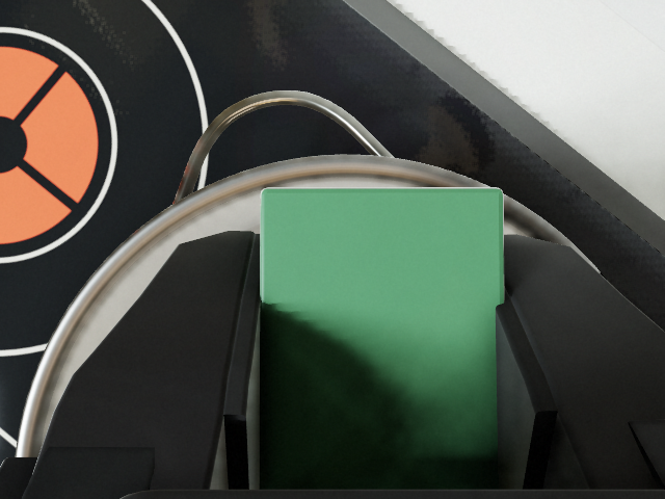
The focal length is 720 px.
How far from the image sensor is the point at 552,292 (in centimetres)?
7.6

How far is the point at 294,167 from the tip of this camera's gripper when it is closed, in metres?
0.05

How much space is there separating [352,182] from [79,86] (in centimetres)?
8.9

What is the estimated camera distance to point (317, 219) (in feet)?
0.25

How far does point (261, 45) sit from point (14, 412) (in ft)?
0.37

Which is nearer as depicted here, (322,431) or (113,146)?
(322,431)

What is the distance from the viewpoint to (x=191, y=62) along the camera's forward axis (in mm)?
187

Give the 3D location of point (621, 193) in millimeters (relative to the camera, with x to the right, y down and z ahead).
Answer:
(74, -14, 186)

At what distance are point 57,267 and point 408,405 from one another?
0.443 feet

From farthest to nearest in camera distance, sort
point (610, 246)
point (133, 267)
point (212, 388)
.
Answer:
point (610, 246) > point (133, 267) > point (212, 388)

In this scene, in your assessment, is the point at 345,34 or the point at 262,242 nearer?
the point at 262,242

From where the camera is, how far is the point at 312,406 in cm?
7.5

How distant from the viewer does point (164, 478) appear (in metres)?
0.05

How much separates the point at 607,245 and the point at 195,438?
153 mm

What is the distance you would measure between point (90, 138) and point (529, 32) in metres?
0.12

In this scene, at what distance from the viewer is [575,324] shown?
0.07 meters

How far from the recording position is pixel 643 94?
0.19 m

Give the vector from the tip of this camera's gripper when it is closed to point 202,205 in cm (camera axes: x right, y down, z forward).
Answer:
(-2.9, -1.8, 4.0)

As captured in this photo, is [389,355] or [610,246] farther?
[610,246]

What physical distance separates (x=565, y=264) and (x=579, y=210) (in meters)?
0.11

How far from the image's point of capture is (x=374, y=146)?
0.15 m

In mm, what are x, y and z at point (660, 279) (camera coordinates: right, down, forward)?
(84, 8, 185)

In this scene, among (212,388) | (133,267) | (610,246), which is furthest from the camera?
(610,246)

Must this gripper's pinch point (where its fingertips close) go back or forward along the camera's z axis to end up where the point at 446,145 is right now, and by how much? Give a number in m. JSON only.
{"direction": "forward", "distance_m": 0.092}

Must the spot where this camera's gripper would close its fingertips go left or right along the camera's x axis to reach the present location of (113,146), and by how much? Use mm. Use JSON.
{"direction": "left", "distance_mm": 61}

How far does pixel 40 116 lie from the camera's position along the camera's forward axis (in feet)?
0.61

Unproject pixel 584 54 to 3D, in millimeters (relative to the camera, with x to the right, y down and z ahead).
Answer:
(67, -52, 192)
